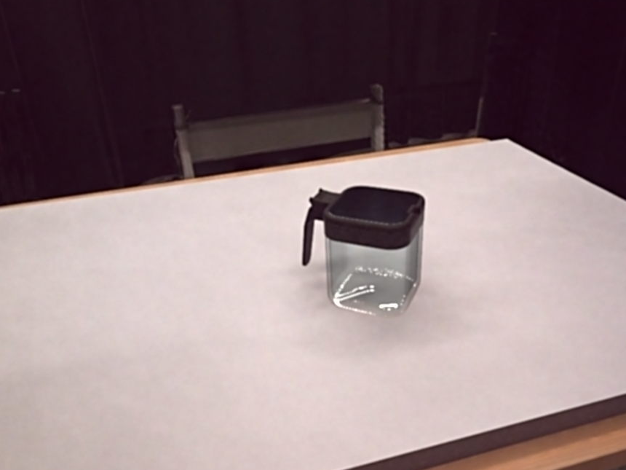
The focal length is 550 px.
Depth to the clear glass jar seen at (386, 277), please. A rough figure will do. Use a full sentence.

From the lens, the clear glass jar seen at (386, 277) is about 45 cm away.

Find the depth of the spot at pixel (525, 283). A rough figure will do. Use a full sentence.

The spot at pixel (525, 283) is at a depth of 51 cm.

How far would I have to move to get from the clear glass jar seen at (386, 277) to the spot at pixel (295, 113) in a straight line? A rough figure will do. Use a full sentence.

The direct distance between the clear glass jar seen at (386, 277) and the spot at pixel (295, 113) works out to 182 cm.

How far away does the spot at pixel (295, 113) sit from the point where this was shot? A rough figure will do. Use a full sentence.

The spot at pixel (295, 113) appears at a camera distance of 219 cm.

